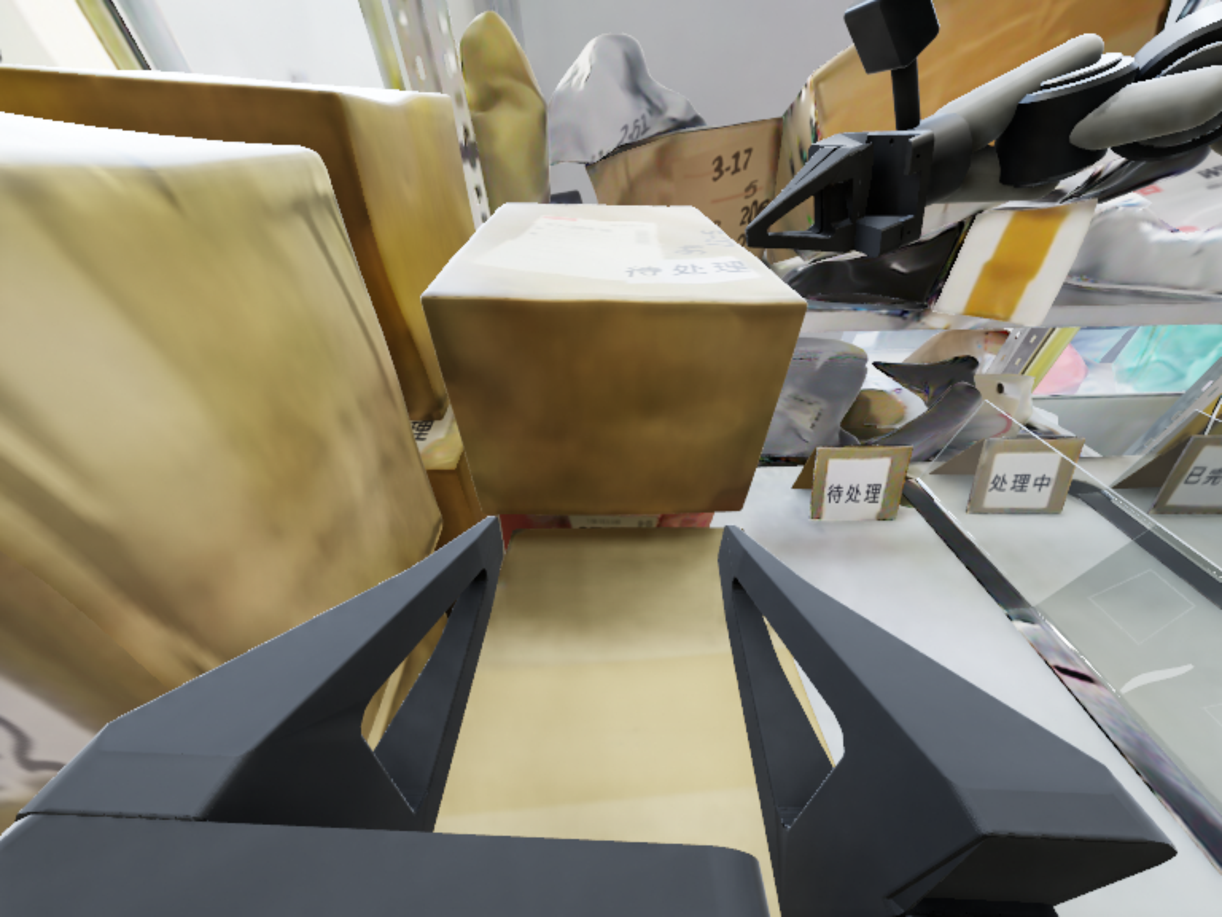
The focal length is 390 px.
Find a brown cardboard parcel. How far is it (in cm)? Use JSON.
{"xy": [568, 366], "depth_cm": 15.1}
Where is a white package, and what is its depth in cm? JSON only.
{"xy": [1004, 247], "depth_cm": 40.8}
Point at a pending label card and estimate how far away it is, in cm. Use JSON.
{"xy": [842, 475], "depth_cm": 46.3}
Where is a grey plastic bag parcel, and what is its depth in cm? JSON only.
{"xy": [600, 86], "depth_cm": 40.7}
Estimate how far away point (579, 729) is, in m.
0.147
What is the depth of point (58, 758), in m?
0.086
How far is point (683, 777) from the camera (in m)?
0.134
